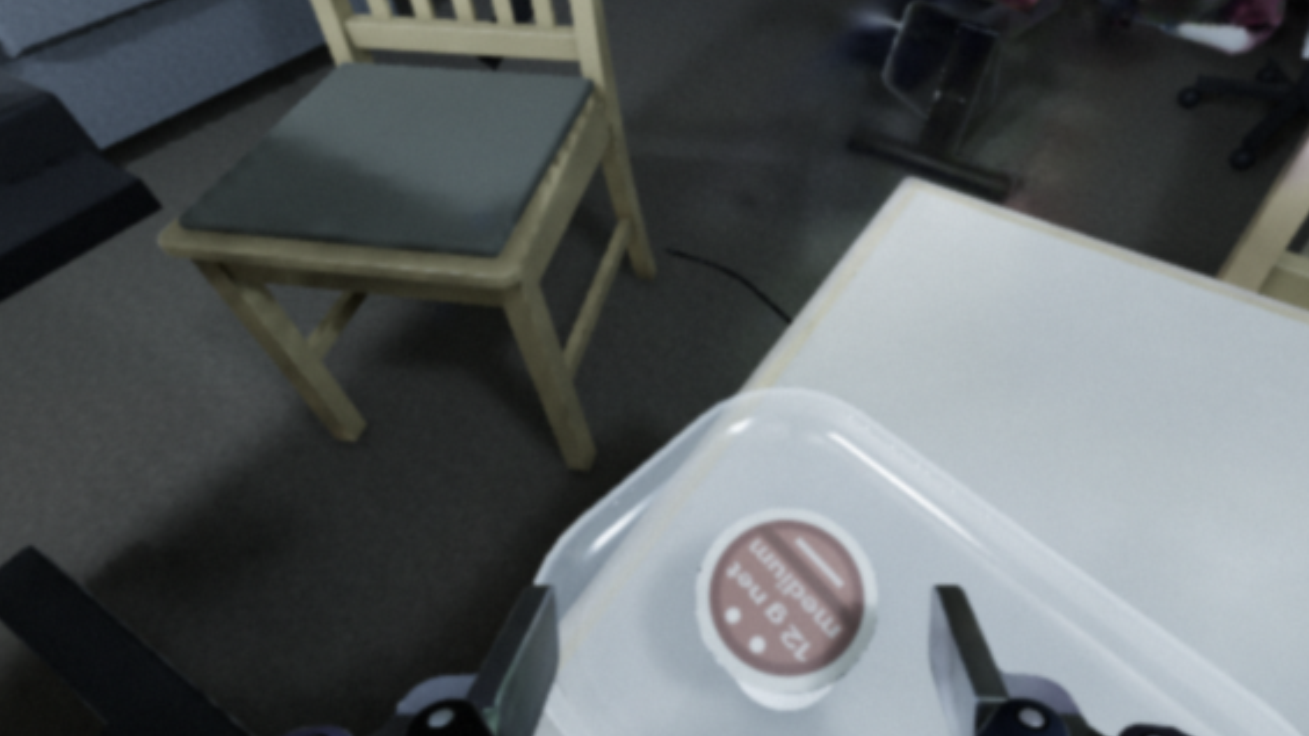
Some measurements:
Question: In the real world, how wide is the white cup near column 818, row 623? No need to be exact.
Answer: 5 cm

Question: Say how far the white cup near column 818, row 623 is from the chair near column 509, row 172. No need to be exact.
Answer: 80 cm

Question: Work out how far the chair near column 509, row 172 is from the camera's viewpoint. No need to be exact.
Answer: 88 cm

